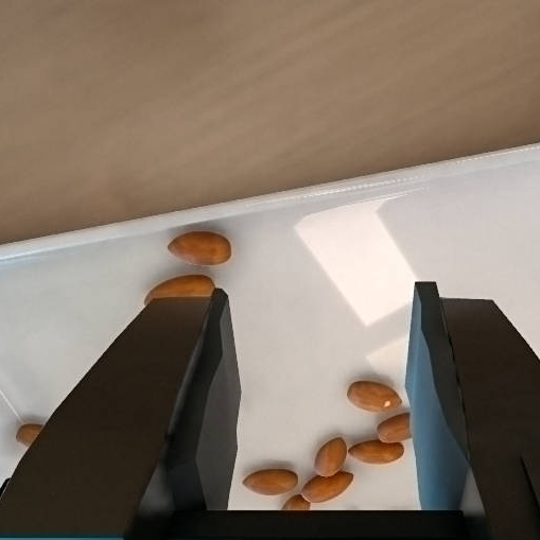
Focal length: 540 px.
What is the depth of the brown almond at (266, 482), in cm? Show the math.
Real size ~ 2.2 cm
Edge pixels: (241, 482), (298, 482)
Apparent size = 298 - 241 = 57 px
Distance = focal length * real size / apparent size = 540 * 2.2 / 57 = 20.8 cm
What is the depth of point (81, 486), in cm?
5.6
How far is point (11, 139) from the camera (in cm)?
13.7
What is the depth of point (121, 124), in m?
0.138
